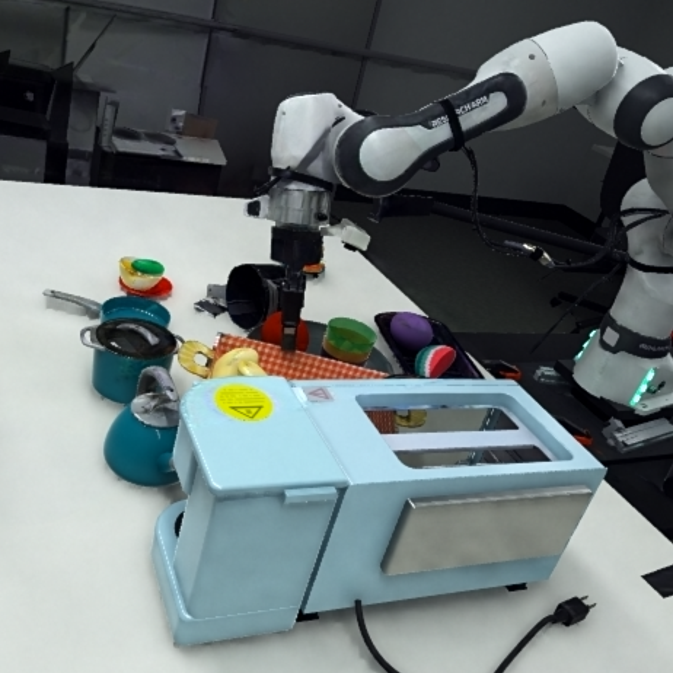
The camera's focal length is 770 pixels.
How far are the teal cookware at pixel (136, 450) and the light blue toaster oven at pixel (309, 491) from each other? 0.312 m.
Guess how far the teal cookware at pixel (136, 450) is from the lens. 0.912 m.
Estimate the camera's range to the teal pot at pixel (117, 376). 1.031 m.
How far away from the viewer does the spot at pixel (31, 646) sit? 0.704 m.
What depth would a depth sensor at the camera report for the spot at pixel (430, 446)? 0.836 m.
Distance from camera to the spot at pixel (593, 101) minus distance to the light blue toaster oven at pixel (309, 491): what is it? 0.423 m.
